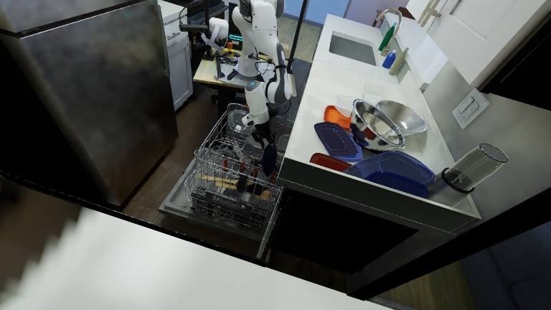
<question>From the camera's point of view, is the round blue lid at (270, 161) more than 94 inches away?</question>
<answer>No.</answer>
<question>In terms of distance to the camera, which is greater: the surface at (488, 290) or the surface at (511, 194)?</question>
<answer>The surface at (488, 290).</answer>
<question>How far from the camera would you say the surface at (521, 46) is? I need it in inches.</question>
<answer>15.3 inches.</answer>
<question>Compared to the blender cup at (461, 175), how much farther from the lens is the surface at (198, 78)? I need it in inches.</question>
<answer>31.2 inches.</answer>
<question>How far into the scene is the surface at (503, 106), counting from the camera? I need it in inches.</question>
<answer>29.4 inches.</answer>
